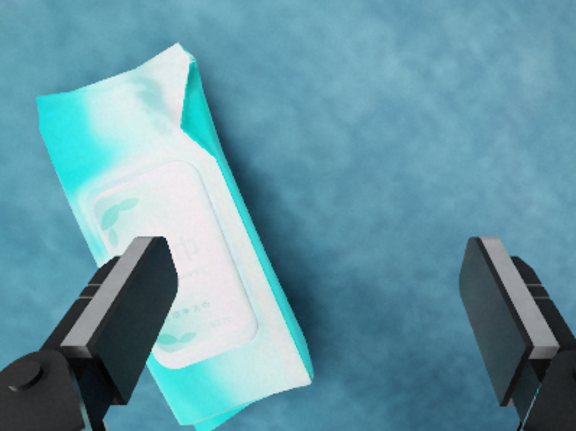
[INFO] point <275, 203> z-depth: 0.238 metres.
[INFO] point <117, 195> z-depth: 0.198 metres.
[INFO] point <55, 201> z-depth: 0.252 metres.
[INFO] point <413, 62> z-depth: 0.212 metres.
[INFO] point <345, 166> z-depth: 0.228 metres.
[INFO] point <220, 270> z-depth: 0.200 metres.
